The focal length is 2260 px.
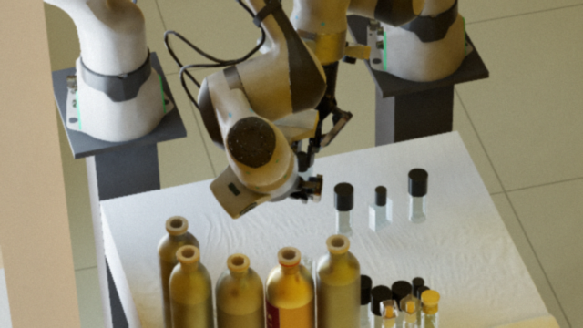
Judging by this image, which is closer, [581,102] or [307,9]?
[307,9]

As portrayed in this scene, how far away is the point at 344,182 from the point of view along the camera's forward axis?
11.791 feet

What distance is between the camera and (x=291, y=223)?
366.3 centimetres

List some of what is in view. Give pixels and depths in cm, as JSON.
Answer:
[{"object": "round bottle", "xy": [343, 220], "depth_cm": 360.6}, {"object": "metallic bottle", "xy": [244, 291], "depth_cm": 331.1}, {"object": "square bottle", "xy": [378, 218], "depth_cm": 362.2}, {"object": "gold bottle", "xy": [300, 297], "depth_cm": 333.0}]

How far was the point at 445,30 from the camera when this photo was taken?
12.683 ft

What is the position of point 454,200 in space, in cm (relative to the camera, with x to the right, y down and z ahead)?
(26.6, 6.0, 369.7)

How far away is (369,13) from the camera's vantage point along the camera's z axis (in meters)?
3.44

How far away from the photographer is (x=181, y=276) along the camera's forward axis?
10.844 feet

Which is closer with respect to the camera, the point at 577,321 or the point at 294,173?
the point at 294,173

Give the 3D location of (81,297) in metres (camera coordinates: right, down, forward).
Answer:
(-0.438, 0.279, 4.721)

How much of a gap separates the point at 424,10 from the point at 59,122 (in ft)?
5.04

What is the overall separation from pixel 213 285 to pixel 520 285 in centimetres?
48.2

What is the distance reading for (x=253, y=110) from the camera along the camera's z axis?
10.531ft

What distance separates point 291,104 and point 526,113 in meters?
2.00

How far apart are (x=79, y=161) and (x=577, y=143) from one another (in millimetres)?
1115

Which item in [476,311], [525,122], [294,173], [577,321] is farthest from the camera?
[525,122]

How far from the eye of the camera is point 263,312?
11.039 ft

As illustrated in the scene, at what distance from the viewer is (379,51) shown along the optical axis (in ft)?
13.04
